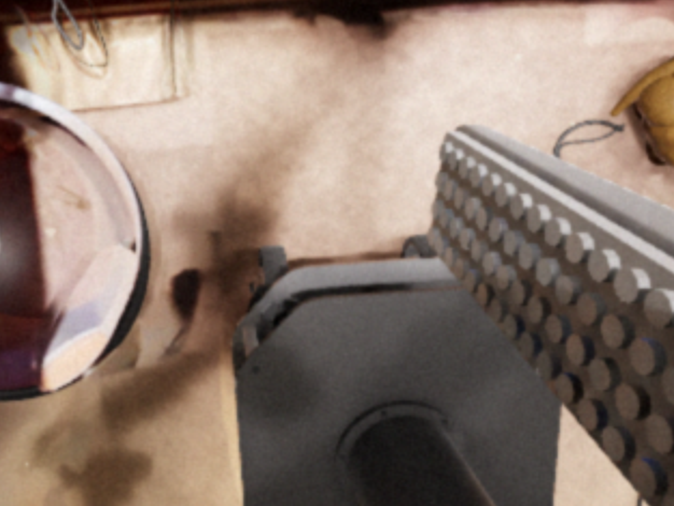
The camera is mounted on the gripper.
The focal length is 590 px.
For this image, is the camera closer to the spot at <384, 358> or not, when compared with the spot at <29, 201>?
yes
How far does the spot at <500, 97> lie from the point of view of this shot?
about 121.6 cm
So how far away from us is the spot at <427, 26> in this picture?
about 114.7 cm
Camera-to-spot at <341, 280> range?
about 97.7 cm
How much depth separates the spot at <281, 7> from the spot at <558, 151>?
about 18.5 cm
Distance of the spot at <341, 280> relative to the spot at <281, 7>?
about 51.7 cm
